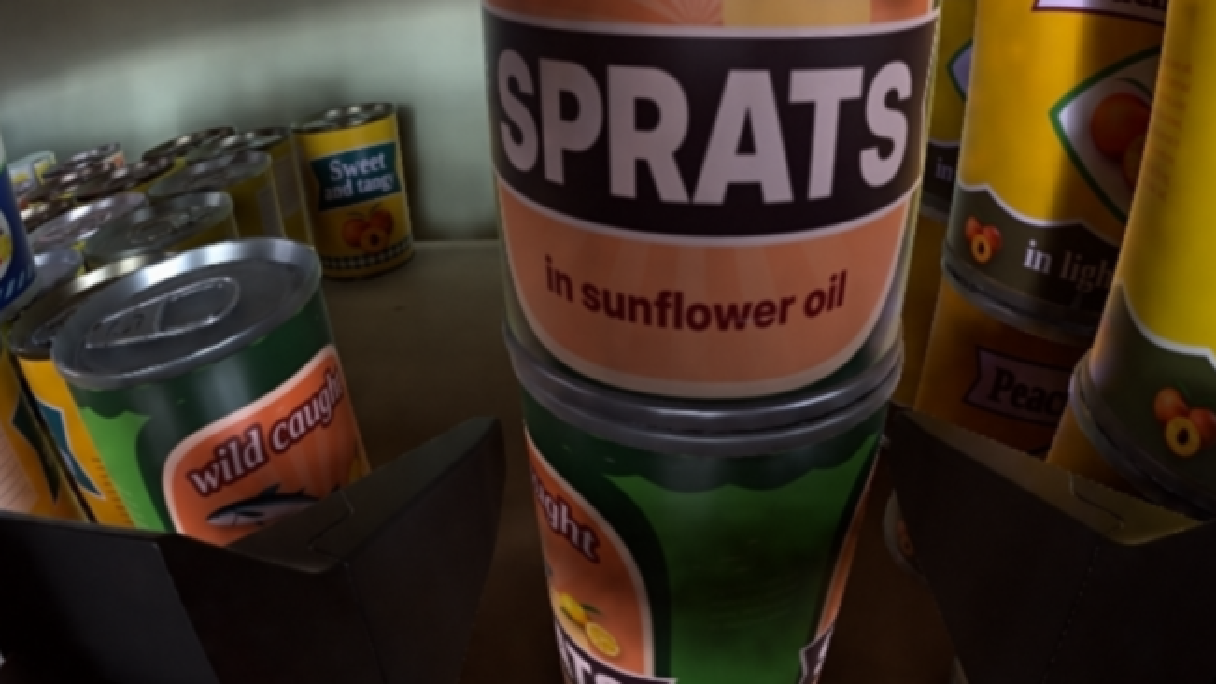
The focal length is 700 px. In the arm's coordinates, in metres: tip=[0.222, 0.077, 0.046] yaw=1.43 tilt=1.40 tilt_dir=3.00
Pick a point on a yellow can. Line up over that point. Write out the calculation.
Yellow can: pixel (363, 167)
Going straight down, the gripper lands at: (689, 663)
Offset right in the image ≈ -0.138 m
Offset up in the image ≈ 0.216 m
Image right, in the arm's axes = (cos(yaw), sin(yaw)) = (cos(1.43), sin(1.43)) = (0.140, 0.990)
Image up, in the arm's axes = (-sin(yaw), cos(yaw)) = (-0.990, 0.140)
Move = offset right × image right + offset up × image up = -0.138 × (0.140, 0.990) + 0.216 × (-0.990, 0.140) = (-0.233, -0.106) m
New position = tip + move = (0.222, 0.077) + (-0.233, -0.106) = (-0.011, -0.029) m
Length of the move = √((-0.233)² + (-0.106)²) = 0.256 m
Lined up before the move (within 0.02 m)? 0.256 ≥ 0.02, so no
